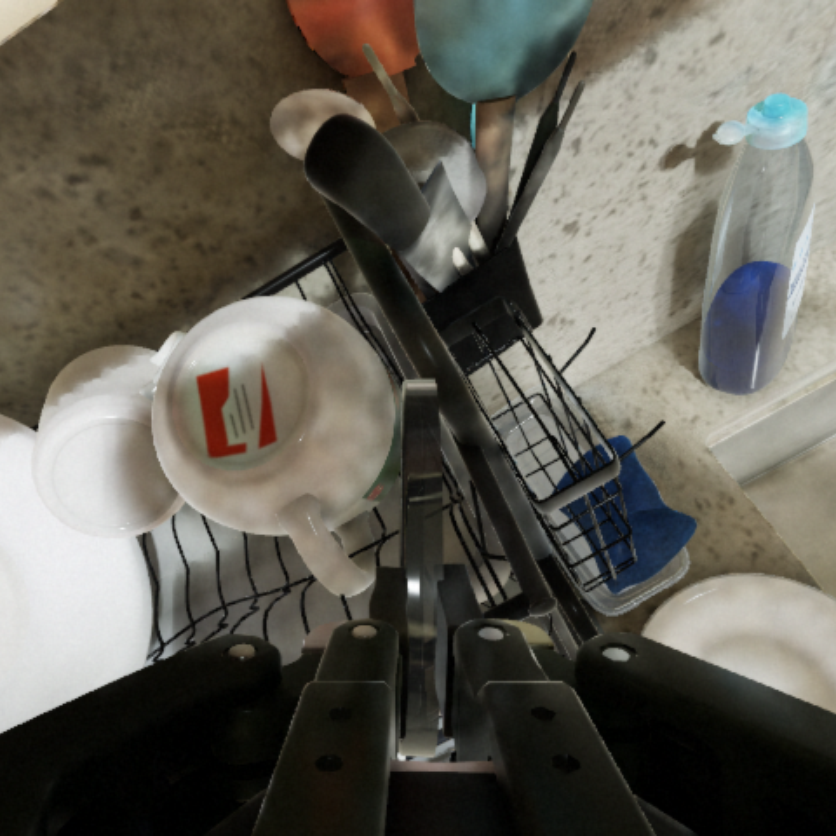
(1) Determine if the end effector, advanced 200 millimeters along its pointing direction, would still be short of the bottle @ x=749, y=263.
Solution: Yes
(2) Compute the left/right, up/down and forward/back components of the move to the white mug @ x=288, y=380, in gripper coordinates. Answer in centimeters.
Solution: Left by 5.3 centimeters; up by 4.6 centimeters; forward by 13.1 centimeters.
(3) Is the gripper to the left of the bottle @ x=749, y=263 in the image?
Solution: Yes
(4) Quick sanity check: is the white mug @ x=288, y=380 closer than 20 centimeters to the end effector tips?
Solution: Yes
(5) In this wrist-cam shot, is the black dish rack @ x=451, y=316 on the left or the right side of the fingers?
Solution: Right.
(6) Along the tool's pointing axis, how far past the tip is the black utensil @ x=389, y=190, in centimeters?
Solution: About 8.3 centimeters.
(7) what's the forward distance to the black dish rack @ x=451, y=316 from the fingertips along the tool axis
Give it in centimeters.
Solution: Roughly 26.1 centimeters.
